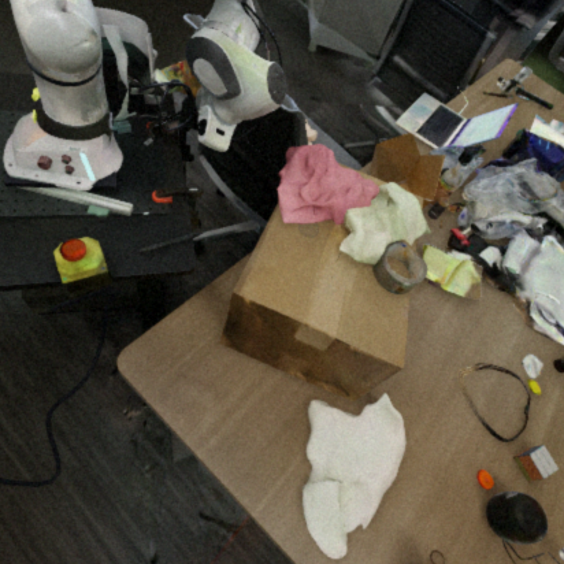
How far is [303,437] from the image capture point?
2.992 ft

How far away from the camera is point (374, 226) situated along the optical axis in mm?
843

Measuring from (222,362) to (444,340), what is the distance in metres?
0.613

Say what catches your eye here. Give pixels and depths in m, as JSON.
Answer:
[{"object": "white cloth", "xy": [330, 504], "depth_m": 0.830}, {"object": "white papers", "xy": [545, 311], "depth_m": 1.236}, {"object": "bag", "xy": [505, 211], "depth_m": 1.290}, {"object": "cardboard box", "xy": [341, 342], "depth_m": 0.758}, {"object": "pink cloth", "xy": [315, 193], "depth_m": 0.889}]

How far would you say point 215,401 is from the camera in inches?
35.79

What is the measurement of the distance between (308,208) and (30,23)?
1.790ft

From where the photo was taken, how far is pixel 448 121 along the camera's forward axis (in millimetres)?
1611

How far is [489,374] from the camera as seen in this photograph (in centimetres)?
109.1

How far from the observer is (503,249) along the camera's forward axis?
127.4 cm

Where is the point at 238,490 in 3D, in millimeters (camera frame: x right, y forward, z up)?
(-85, 838, -417)

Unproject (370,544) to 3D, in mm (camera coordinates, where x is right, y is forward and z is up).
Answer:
(182, 842, -532)

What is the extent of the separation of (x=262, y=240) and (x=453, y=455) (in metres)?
0.688

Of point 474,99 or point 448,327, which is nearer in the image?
point 448,327

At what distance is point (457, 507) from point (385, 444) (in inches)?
8.68

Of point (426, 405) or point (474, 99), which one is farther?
point (474, 99)

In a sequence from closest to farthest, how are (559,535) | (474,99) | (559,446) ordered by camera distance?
(559,535)
(559,446)
(474,99)

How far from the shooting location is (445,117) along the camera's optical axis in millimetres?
1621

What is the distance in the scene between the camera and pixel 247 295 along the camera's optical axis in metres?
0.754
